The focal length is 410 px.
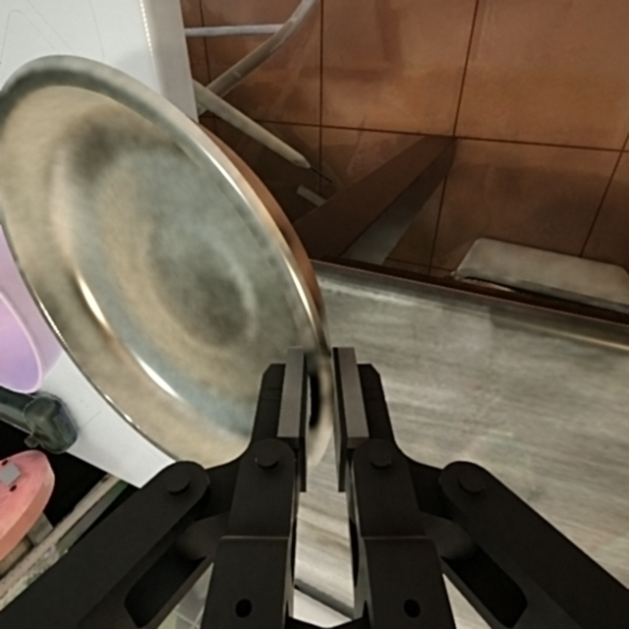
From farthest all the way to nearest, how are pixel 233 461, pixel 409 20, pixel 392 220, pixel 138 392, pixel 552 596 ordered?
pixel 409 20
pixel 392 220
pixel 138 392
pixel 233 461
pixel 552 596

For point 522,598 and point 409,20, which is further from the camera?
point 409,20

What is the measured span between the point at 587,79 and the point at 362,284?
0.772 meters

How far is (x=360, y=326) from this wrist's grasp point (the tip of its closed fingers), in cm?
11.9

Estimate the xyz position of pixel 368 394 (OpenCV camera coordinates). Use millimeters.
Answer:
(15, 22, 114)

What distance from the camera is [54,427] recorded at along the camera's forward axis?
0.479 meters

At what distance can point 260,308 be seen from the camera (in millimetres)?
156

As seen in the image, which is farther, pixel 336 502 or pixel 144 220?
pixel 336 502

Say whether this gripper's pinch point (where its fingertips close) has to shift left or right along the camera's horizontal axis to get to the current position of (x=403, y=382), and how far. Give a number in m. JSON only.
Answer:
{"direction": "right", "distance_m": 0.052}

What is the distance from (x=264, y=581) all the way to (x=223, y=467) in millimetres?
33

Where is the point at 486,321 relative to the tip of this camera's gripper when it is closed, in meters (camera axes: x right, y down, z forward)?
(0.085, -0.018, 0.080)

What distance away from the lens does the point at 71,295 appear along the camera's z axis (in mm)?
205

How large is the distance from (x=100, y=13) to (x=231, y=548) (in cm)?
25.1

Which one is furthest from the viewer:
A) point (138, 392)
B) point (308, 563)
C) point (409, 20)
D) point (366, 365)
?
point (409, 20)

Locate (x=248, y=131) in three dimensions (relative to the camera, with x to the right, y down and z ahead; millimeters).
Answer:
(-103, -286, 640)

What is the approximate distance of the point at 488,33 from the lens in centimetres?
74.1

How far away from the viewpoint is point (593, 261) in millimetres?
840

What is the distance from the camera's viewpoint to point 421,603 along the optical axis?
6.3 cm

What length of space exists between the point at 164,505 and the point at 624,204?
97.3 centimetres

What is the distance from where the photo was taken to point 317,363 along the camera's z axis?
0.358 ft

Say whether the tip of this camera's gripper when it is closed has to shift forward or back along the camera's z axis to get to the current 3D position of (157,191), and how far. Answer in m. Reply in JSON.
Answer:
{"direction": "forward", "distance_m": 0.029}

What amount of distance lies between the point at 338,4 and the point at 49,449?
0.918 meters

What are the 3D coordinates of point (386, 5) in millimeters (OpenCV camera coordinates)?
(138, -589, 783)

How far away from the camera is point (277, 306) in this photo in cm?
15.1

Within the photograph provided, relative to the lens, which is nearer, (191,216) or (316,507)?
(191,216)

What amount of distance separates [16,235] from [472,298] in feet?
0.704

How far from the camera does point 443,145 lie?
0.756 meters
